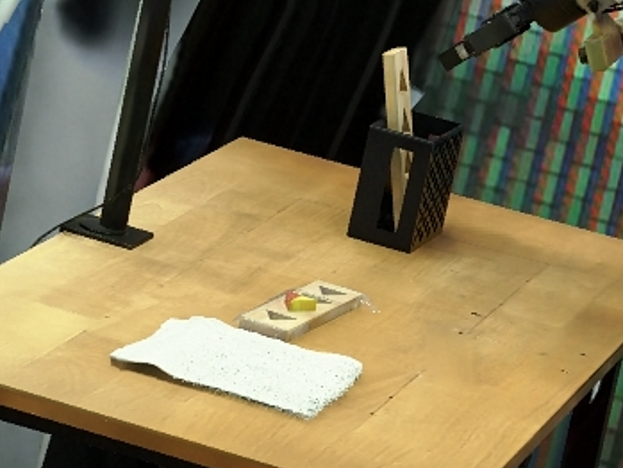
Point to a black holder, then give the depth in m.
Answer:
(420, 183), 4.066 m

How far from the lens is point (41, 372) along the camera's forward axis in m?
3.385

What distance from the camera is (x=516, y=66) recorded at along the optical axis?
4602 mm

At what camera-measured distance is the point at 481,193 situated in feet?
15.259

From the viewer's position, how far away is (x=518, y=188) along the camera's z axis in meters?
4.633

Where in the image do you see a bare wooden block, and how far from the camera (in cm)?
(397,115), 409.7 cm

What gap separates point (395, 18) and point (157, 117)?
333 millimetres

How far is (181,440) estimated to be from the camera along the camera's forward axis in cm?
328.3

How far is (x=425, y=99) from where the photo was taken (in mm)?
4649

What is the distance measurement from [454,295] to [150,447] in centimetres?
74.1

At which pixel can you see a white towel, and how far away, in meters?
(206,359), 3.515 meters

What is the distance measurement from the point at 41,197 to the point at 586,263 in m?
1.134

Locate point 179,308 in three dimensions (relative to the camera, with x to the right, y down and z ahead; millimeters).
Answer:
(-137, 77, 3688)

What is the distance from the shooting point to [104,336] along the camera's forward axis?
3.538 m

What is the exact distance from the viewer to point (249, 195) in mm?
4200

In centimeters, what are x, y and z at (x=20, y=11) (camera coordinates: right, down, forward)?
(-40.3, -30.8, 491.0)
